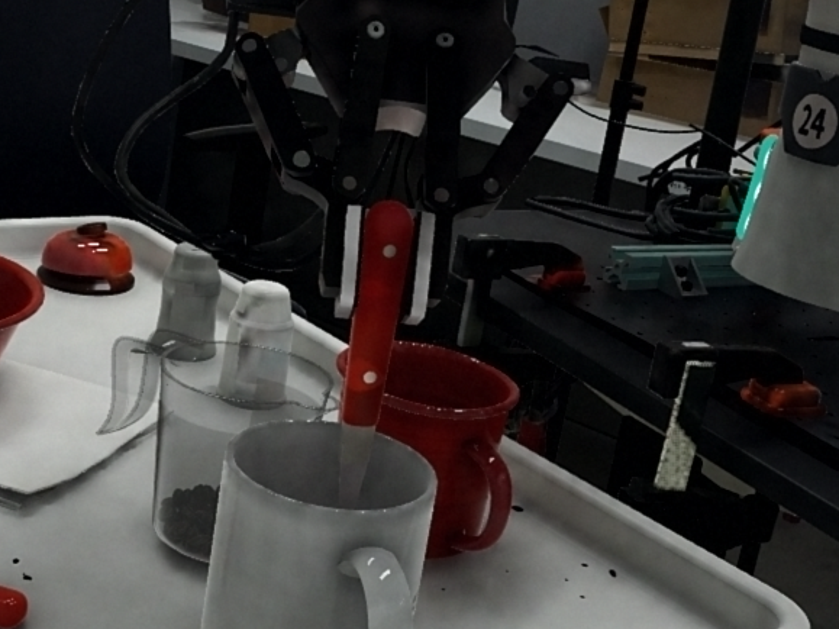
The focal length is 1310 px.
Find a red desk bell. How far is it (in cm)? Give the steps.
Position in the image: (90, 270)
Edge pixels: (40, 258), (131, 258)
Size in the image = 131 − 40 = 91 px
True size ≈ 6.5 cm
Depth = focal length × true size / size in the image = 1310 × 6.5 / 91 = 93.6 cm
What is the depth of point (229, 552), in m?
0.482
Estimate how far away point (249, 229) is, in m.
2.202
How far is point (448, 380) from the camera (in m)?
0.697
